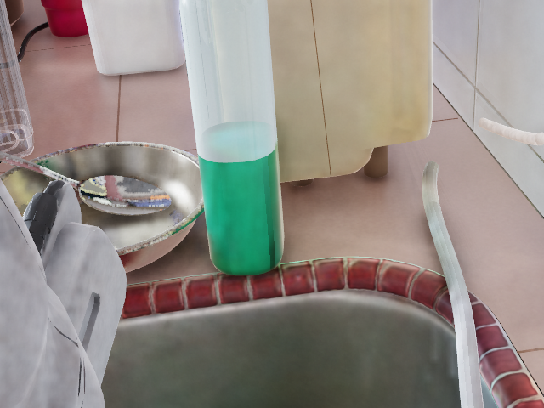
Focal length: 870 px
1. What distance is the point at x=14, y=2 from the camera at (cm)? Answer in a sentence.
The camera is separated from the point at x=14, y=2 by 100.8 cm.
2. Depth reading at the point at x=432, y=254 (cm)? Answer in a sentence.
The camera sees the point at x=432, y=254 at a depth of 54.5 cm.
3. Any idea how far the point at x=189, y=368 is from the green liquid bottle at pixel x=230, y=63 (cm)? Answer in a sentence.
Taking depth into account, the point at x=189, y=368 and the green liquid bottle at pixel x=230, y=63 are 19.8 cm apart.
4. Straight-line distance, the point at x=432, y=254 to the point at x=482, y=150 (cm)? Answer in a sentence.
As the crow flies, the point at x=432, y=254 to the point at x=482, y=150 is 15.4 cm.
